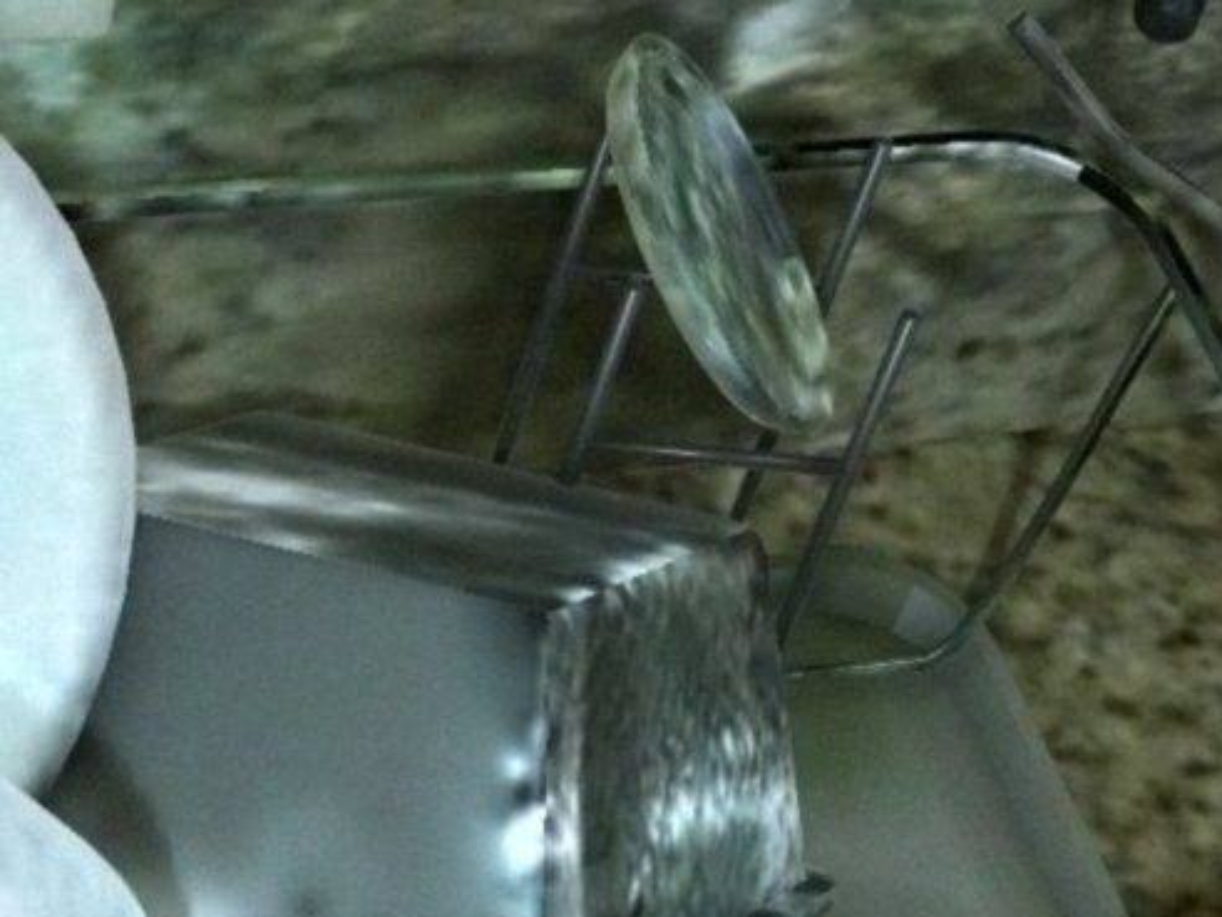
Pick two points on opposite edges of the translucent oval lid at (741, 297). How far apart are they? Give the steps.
True span ~ 7.4 cm
Endpoints: (629, 45), (802, 434)
Span in pixels = sqrt((802 - 629)**2 + (434 - 45)**2) = 426 px
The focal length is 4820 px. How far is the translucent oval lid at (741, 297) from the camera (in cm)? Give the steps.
Depth = focal length * true span / span in pixels = 4820 * 7.4 / 426 = 83.7 cm
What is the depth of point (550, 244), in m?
0.979
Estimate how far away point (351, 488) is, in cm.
83.3
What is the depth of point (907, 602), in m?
1.032
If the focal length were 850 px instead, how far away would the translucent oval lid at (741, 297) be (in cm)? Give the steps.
Depth = focal length * true span / span in pixels = 850 * 7.4 / 426 = 14.8 cm
